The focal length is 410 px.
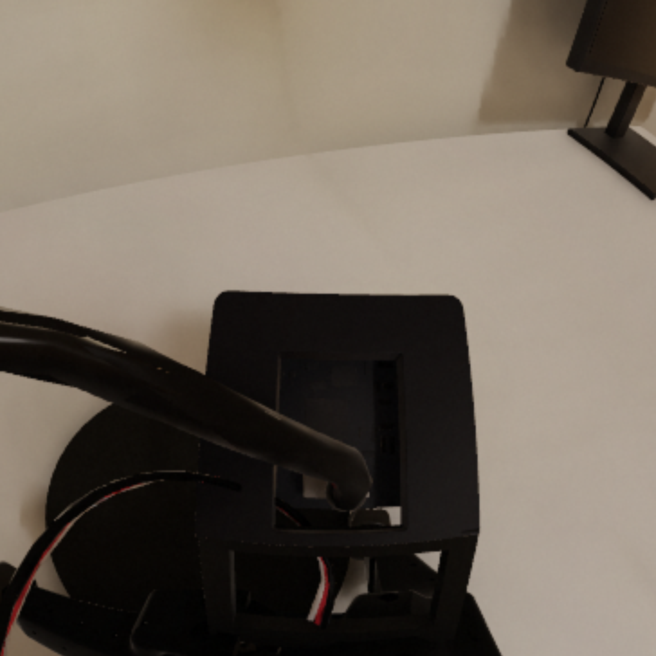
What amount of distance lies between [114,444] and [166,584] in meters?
0.061

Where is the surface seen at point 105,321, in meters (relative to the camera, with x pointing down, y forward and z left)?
(0.002, 0.189, 0.113)

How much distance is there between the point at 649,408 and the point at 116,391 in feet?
0.897

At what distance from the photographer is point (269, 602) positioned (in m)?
0.127

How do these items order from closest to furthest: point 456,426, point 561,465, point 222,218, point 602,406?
point 456,426 < point 561,465 < point 602,406 < point 222,218

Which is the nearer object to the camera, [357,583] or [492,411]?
[357,583]

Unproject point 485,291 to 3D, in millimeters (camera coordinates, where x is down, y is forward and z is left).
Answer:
(-20, 237, -96)

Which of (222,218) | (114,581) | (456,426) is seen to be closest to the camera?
(456,426)

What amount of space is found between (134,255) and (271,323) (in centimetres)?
18.0

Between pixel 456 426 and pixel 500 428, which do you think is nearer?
pixel 456 426

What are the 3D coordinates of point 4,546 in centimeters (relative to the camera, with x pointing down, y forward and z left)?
(10.1, 11.6, 12.8)

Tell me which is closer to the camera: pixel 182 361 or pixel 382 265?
pixel 182 361

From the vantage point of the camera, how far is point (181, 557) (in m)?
0.131

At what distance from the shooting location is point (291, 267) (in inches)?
8.99

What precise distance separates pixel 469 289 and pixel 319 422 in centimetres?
18.6

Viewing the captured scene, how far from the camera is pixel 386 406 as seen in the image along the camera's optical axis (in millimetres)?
78

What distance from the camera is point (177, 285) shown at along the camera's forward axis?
0.209 metres

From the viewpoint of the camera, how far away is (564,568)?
14.3 cm

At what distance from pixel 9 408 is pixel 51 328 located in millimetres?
187

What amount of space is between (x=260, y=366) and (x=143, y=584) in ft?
0.389

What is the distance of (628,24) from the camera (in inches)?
8.61

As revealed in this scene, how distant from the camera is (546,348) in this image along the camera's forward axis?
215mm

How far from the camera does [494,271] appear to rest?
24.8 cm
